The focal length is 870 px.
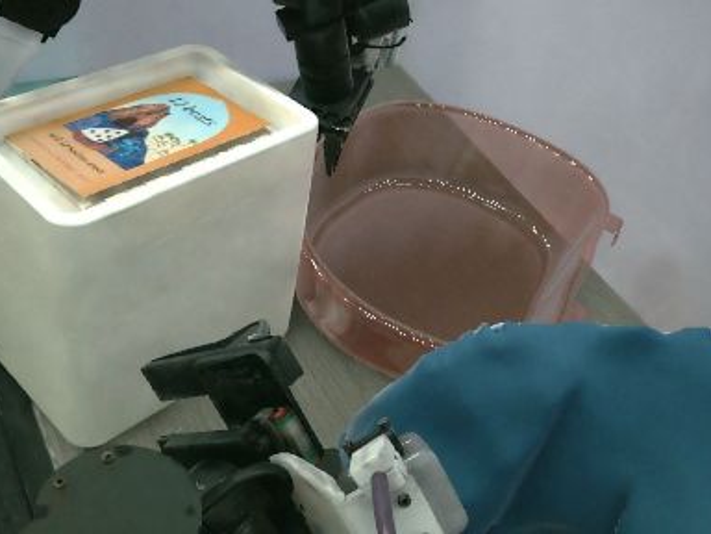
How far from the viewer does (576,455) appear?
49.5cm

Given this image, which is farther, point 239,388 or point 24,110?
point 24,110

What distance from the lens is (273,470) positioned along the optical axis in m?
0.37

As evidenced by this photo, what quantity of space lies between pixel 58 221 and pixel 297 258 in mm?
296

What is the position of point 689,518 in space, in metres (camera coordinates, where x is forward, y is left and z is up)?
(0.450, -0.174, -0.130)

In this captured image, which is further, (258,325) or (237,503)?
(258,325)

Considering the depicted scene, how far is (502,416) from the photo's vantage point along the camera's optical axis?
495 millimetres

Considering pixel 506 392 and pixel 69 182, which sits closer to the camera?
pixel 506 392

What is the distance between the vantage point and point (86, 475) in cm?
31.3

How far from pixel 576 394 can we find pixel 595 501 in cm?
8.2

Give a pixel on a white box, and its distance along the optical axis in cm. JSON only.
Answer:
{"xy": [154, 282], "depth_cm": 74.8}

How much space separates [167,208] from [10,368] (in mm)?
291

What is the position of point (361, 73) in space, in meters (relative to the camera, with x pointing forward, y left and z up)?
(0.987, -0.007, 0.219)

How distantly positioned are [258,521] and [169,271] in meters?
0.40

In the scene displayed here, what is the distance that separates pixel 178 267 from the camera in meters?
0.76

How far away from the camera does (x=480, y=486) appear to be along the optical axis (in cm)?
53.1

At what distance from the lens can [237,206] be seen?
77.1cm

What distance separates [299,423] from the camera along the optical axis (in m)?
0.39
